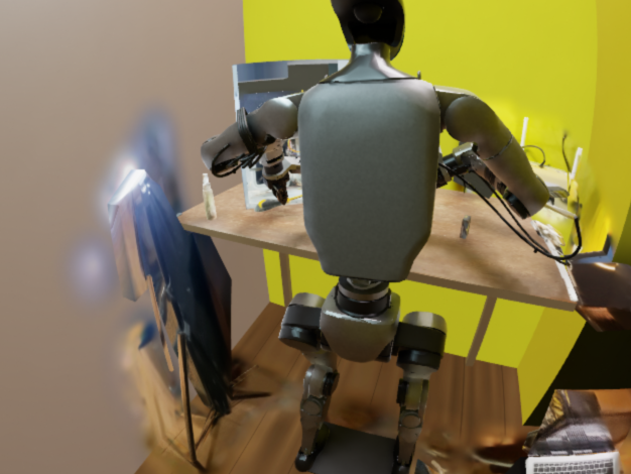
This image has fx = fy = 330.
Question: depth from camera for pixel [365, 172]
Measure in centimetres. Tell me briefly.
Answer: From the lens, pixel [365, 172] is about 42.3 cm away.

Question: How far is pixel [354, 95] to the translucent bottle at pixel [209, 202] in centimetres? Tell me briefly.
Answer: The distance separating pixel [354, 95] and the translucent bottle at pixel [209, 202] is roughly 56.8 cm.

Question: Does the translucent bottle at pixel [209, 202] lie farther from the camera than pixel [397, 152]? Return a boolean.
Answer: True

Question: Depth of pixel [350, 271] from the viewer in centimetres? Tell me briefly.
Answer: Pixel [350, 271] sits 47.3 cm from the camera.

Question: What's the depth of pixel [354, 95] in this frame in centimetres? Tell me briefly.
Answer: In this image, the depth of pixel [354, 95] is roughly 40.6 cm.

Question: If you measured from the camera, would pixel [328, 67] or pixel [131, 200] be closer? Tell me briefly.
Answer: Between pixel [328, 67] and pixel [131, 200], the one that comes first in depth is pixel [131, 200].

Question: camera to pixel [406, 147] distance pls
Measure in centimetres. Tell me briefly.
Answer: Pixel [406, 147] appears at a camera distance of 39.6 cm.

